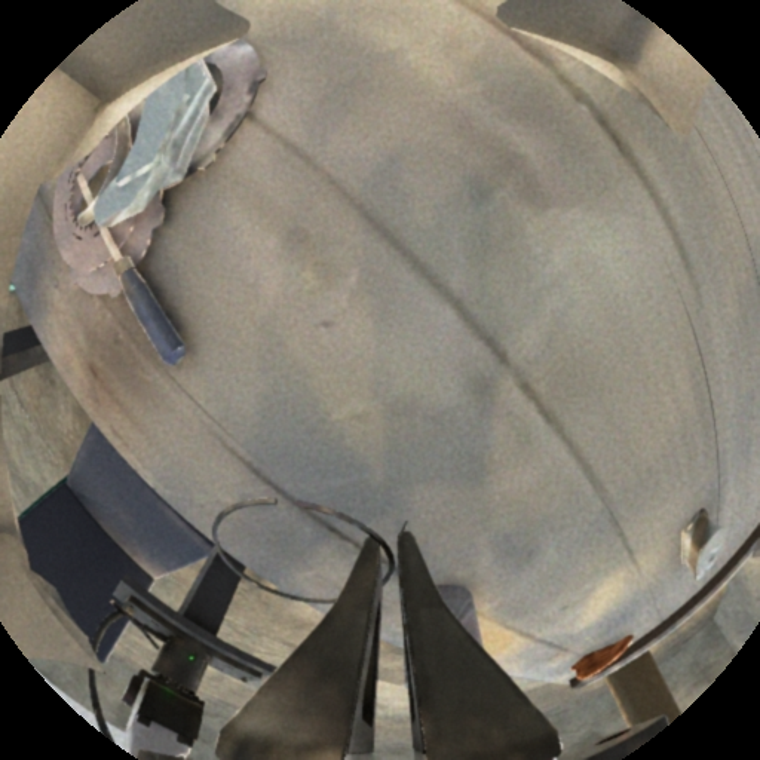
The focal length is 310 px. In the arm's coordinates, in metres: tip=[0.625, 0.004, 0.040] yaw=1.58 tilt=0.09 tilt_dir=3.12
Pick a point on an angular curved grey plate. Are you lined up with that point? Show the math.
Angular curved grey plate: pixel (153, 147)
Going straight down, the gripper lands at: (389, 452)
Gap right in the image ≈ -0.089 m
Gap up in the image ≈ 0.150 m
Image right, in the arm's axes = (cos(yaw), sin(yaw)) = (cos(1.58), sin(1.58)) = (-0.009, 1.000)
Image up, in the arm's axes = (-sin(yaw), cos(yaw)) = (-1.000, -0.009)
Move = gap right × image right + gap up × image up = -0.089 × (-0.009, 1.000) + 0.150 × (-1.000, -0.009) = (-0.149, -0.090) m
New position = tip + move = (0.625, 0.004) + (-0.149, -0.090) = (0.476, -0.086) m
Length of the move = √((-0.149)² + (-0.090)²) = 0.174 m
Lined up (within 0.02 m)? 0.174 ≥ 0.02, so no
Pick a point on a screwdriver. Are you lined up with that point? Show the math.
Screwdriver: pixel (172, 346)
Going straight down, the gripper lands at: (389, 452)
Gap right in the image ≈ -0.098 m
Gap up in the image ≈ 0.062 m
Image right, in the arm's axes = (cos(yaw), sin(yaw)) = (cos(1.58), sin(1.58)) = (-0.009, 1.000)
Image up, in the arm's axes = (-sin(yaw), cos(yaw)) = (-1.000, -0.009)
Move = gap right × image right + gap up × image up = -0.098 × (-0.009, 1.000) + 0.062 × (-1.000, -0.009) = (-0.061, -0.099) m
New position = tip + move = (0.625, 0.004) + (-0.061, -0.099) = (0.564, -0.095) m
Length of the move = √((-0.061)² + (-0.099)²) = 0.116 m
Lined up (within 0.02 m)? 0.116 ≥ 0.02, so no
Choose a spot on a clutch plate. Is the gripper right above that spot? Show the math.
Clutch plate: pixel (233, 112)
Going straight down, the gripper lands at: (389, 452)
Gap right in the image ≈ -0.064 m
Gap up in the image ≈ 0.173 m
Image right, in the arm's axes = (cos(yaw), sin(yaw)) = (cos(1.58), sin(1.58)) = (-0.009, 1.000)
Image up, in the arm's axes = (-sin(yaw), cos(yaw)) = (-1.000, -0.009)
Move = gap right × image right + gap up × image up = -0.064 × (-0.009, 1.000) + 0.173 × (-1.000, -0.009) = (-0.172, -0.066) m
New position = tip + move = (0.625, 0.004) + (-0.172, -0.066) = (0.453, -0.062) m
Length of the move = √((-0.172)² + (-0.066)²) = 0.184 m
Lined up (within 0.02 m)? 0.184 ≥ 0.02, so no
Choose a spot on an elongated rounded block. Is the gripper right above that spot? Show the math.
Elongated rounded block: pixel (690, 544)
Going straight down, the gripper lands at: (389, 452)
Gap right in the image ≈ 0.300 m
Gap up in the image ≈ -0.143 m
Image right, in the arm's axes = (cos(yaw), sin(yaw)) = (cos(1.58), sin(1.58)) = (-0.009, 1.000)
Image up, in the arm's axes = (-sin(yaw), cos(yaw)) = (-1.000, -0.009)
Move = gap right × image right + gap up × image up = 0.300 × (-0.009, 1.000) + (-0.143) × (-1.000, -0.009) = (0.140, 0.301) m
New position = tip + move = (0.625, 0.004) + (0.140, 0.301) = (0.765, 0.305) m
Length of the move = √(0.140² + 0.301²) = 0.332 m
Lined up (within 0.02 m)? 0.332 ≥ 0.02, so no
